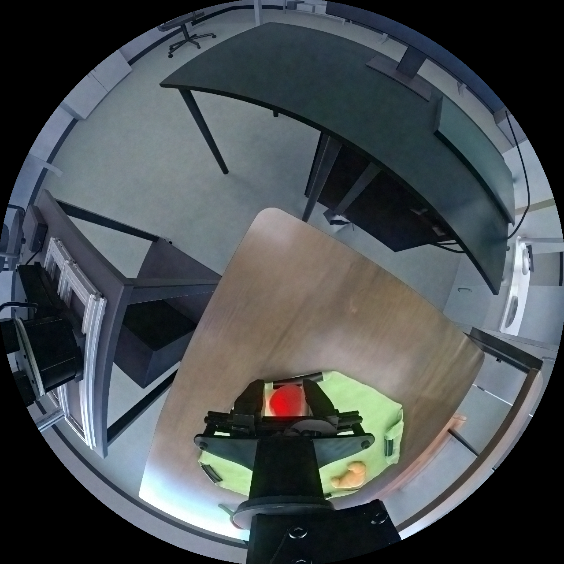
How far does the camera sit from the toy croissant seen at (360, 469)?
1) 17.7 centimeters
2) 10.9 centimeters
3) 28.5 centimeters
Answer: 1
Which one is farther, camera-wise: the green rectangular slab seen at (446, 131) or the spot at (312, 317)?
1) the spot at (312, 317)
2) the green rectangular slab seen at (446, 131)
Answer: 2
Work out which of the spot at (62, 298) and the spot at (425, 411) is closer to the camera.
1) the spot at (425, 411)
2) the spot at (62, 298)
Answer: 2
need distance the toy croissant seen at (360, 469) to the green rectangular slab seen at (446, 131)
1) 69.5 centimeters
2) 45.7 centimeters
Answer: 1
